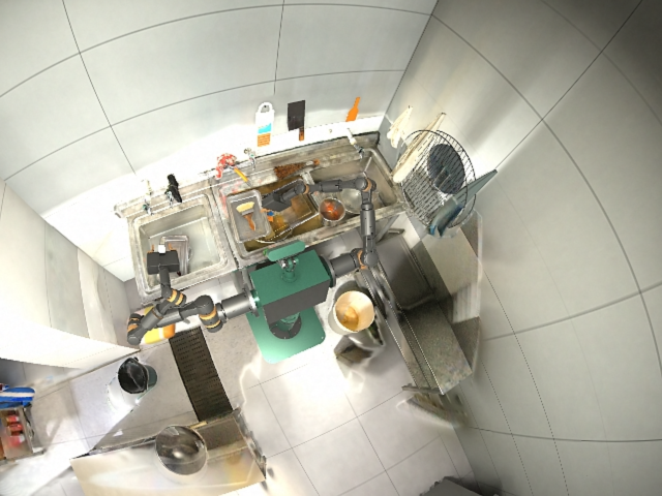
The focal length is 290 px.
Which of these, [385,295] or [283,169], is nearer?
[283,169]

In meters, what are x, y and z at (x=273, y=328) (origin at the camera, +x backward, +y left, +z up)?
(-2.086, 0.423, -0.591)

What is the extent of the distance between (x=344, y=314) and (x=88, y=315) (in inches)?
78.26

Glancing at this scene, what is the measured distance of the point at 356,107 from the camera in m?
1.664

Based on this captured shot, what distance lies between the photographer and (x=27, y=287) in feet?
2.729

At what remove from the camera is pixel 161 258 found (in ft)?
3.532

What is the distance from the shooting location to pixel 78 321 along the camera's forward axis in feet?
4.009

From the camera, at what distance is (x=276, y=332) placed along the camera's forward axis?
207.9 cm

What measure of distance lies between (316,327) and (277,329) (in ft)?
0.949

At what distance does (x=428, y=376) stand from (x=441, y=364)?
0.521ft

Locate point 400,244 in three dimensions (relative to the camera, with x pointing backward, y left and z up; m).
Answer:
(-2.115, -0.512, 0.027)

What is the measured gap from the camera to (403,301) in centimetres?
194.3

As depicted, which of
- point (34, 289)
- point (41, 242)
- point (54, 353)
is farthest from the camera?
point (54, 353)

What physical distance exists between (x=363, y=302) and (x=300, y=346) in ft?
1.998

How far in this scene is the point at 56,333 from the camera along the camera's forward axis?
100.9cm

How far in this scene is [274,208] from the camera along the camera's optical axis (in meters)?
1.526

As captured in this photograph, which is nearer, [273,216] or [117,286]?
[273,216]
